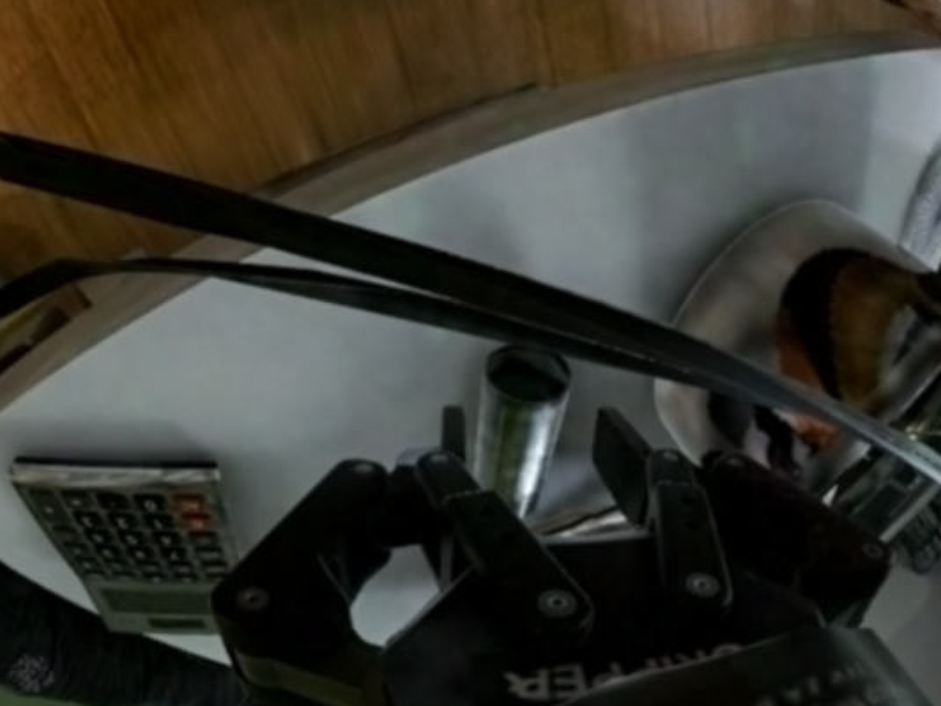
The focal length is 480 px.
Prompt: depth from camera for the silver calculator at <160, 570>
Response: 18.9 cm.

Prompt: depth from camera for the round coaster at <924, 223>
Response: 21.9 cm.

Prompt: depth from camera for point <915, 87>
Response: 15.4 cm.

Prompt: depth from camera for point <680, 229>
Response: 17.2 cm.

Prompt: State whether point <915, 87> appears left or right of the gripper.
Response: Right.

Prompt: Horizontal alignment with the round coaster at <924, 223> requires moving which way, left or right?
Response: Right.

Prompt: Alignment to the silver calculator at <160, 570>, two components please: lateral and vertical.
Response: 17.5 cm to the left; 8.6 cm down.

